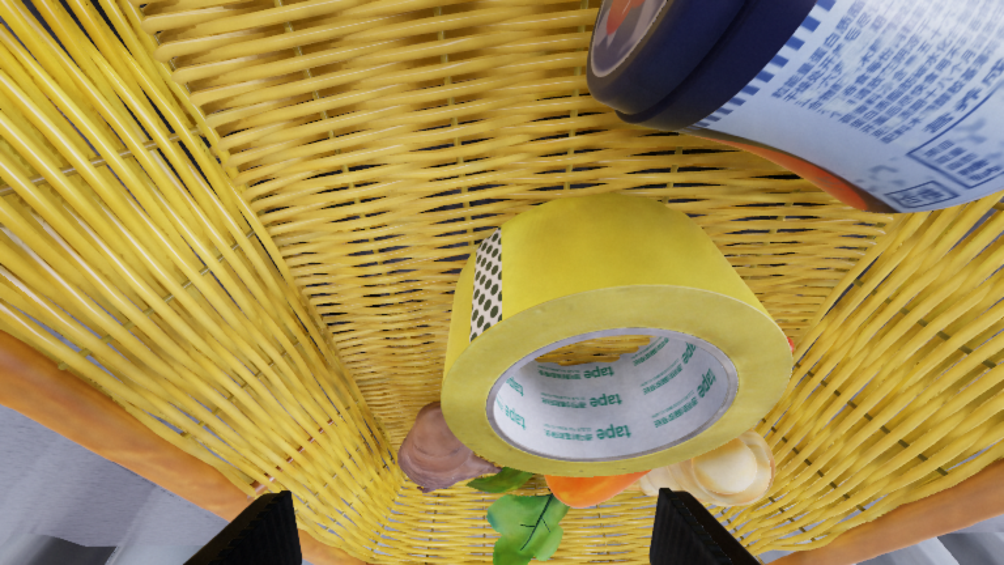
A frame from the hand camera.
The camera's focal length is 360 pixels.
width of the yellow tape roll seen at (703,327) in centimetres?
To grasp the yellow tape roll seen at (703,327), the gripper must open about 9.9 cm.
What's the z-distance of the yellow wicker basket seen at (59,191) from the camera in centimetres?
The yellow wicker basket seen at (59,191) sits 8.3 cm from the camera.
